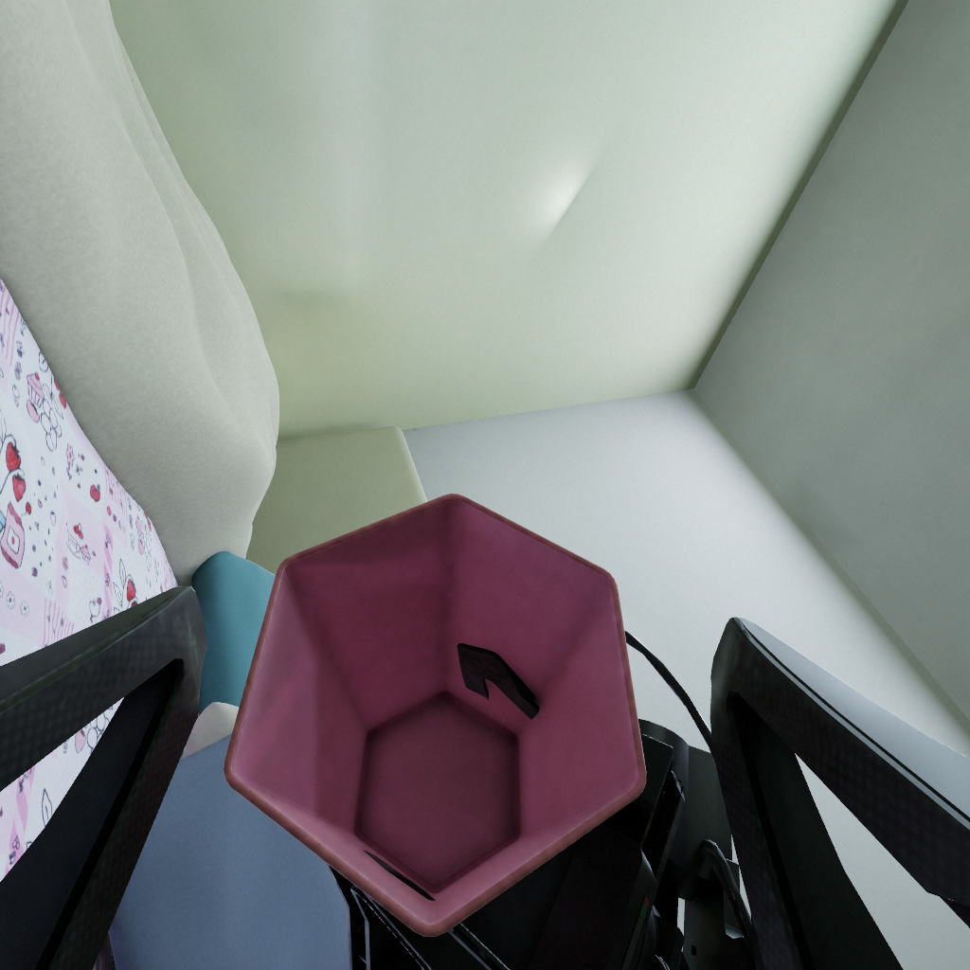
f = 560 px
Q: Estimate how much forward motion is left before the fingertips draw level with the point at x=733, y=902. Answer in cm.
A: about 4 cm
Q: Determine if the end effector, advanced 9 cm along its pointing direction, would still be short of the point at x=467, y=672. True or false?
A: false
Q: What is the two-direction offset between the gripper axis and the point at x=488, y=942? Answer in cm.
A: 1 cm right / 13 cm down
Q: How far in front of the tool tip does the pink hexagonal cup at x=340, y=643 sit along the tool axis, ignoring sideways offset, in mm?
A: about 25 mm
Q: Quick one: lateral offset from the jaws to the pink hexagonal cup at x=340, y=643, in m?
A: 0.03 m left
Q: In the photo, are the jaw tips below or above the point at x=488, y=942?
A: above
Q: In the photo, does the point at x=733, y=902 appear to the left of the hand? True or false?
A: false
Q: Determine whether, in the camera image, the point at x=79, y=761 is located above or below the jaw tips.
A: below
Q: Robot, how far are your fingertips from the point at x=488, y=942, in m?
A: about 0.13 m
